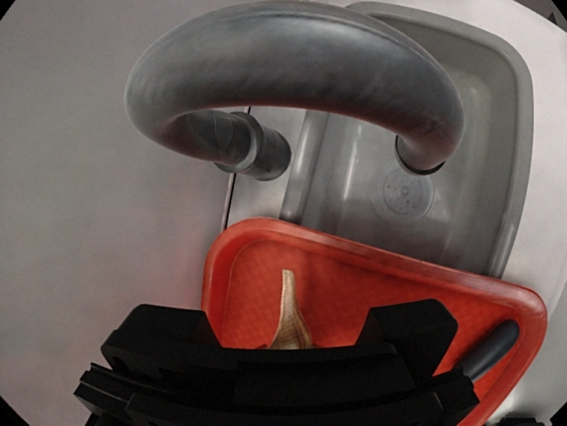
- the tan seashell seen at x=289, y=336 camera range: 13.0 cm
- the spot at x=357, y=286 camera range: 15.5 cm
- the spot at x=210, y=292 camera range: 18.5 cm
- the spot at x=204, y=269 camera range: 18.4 cm
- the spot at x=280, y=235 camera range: 16.0 cm
